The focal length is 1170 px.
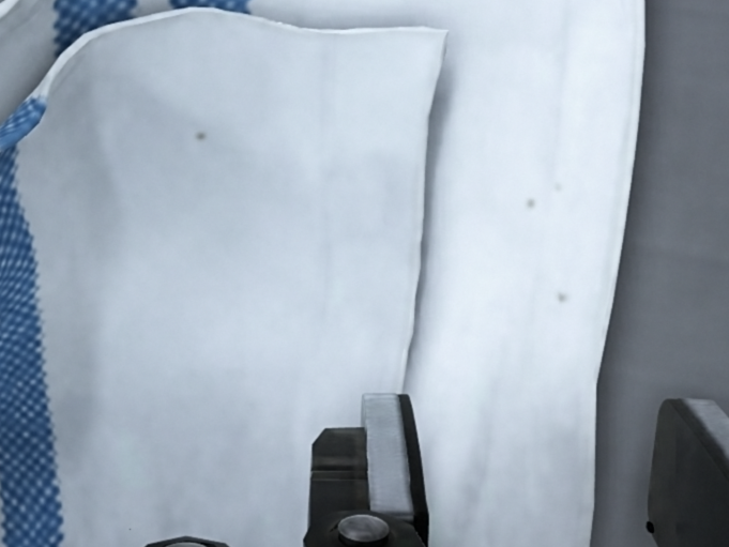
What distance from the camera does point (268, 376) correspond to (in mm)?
201

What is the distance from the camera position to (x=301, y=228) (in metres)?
0.185

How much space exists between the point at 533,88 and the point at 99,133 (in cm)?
6.7

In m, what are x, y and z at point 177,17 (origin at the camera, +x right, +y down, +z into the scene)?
(-0.026, -0.035, 0.159)

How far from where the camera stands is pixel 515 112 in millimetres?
183

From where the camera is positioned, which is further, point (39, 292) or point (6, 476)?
point (6, 476)

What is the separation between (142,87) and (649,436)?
0.349 feet

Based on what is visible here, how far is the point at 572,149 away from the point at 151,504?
0.097 m

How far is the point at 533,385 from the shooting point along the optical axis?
0.193 m

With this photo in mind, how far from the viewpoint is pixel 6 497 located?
20.4cm

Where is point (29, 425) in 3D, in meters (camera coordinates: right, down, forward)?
(-0.058, 0.026, 0.201)

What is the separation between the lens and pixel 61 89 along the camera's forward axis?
6.20 inches

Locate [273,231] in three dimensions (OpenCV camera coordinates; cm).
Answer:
(-1.4, -0.7, 18.5)

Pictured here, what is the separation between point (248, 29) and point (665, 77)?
68 millimetres

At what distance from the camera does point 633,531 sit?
213 millimetres

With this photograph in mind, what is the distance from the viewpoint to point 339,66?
0.169 metres

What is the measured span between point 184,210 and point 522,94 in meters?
0.056

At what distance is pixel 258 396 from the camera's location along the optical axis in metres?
0.203
